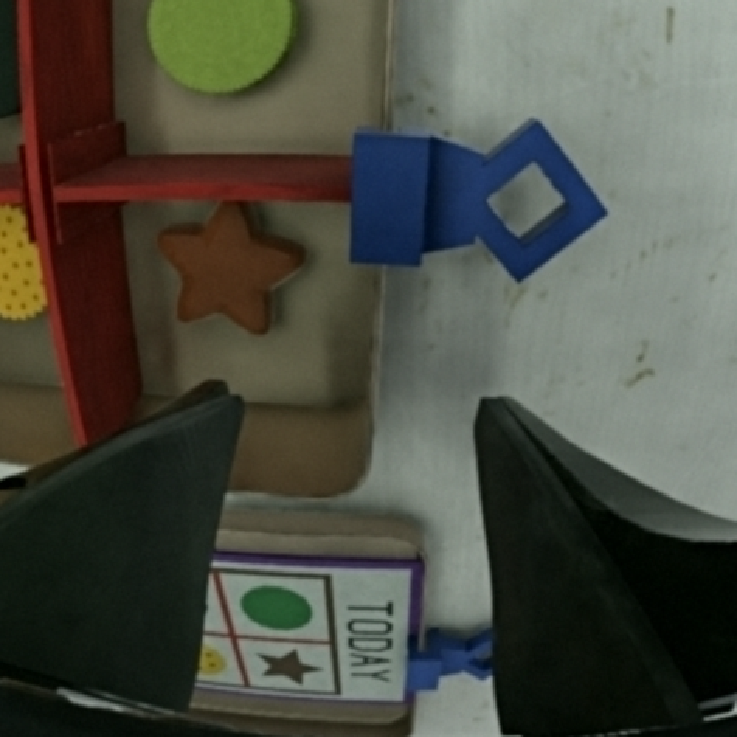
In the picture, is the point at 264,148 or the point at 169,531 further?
the point at 264,148

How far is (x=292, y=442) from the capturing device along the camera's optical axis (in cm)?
20.5

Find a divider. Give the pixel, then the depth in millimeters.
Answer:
(72, 22), 136 millimeters

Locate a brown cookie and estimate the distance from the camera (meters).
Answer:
[213, 280], 0.189 meters

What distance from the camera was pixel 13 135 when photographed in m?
0.18

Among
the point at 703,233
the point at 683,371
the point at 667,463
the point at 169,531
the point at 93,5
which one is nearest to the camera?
the point at 169,531

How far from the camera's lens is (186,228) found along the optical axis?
0.607 feet

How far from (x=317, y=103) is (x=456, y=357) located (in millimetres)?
100

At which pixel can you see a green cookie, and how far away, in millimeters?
(205, 33), 151 millimeters

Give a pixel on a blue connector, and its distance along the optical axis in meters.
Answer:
[397,190], 0.128 meters

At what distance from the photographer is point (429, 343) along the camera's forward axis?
0.21m

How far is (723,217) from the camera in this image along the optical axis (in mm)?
184

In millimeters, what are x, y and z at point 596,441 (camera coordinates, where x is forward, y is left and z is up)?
(230, -92, -29)

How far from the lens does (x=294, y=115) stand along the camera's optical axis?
0.573 feet

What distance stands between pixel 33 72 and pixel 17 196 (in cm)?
3.4

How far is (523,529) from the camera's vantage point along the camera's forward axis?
0.10 metres

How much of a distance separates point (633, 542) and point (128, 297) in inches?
7.32

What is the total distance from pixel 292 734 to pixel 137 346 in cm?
26.8

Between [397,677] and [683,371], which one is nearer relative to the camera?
[683,371]

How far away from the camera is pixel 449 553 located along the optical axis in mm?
263

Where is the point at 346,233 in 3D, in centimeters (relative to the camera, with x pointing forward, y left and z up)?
(19.3, 0.7, 4.4)
